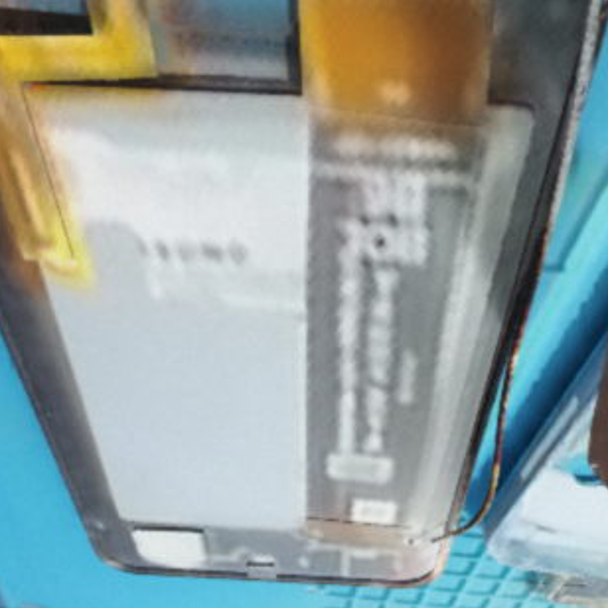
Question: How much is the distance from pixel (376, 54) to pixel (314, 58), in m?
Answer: 0.006 meters

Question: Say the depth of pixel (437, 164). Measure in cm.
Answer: 7.2 centimeters

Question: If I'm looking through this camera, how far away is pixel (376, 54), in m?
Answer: 0.065 meters

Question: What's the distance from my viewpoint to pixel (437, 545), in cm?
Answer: 12.4 centimeters

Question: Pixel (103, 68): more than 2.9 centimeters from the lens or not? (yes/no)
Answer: yes

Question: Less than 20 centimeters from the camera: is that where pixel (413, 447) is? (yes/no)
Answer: yes

